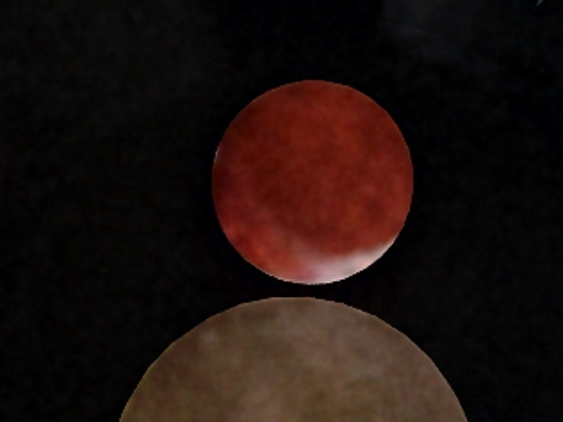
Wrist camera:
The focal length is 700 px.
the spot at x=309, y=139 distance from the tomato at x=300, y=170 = 7 mm.
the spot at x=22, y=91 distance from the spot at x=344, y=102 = 86 mm.
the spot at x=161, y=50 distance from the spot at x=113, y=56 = 13 mm.
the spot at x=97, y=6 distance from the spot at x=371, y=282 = 102 mm.
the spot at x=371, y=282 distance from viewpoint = 186 mm.
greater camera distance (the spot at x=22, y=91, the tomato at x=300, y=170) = The spot at x=22, y=91.
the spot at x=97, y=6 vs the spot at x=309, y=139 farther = The spot at x=97, y=6.
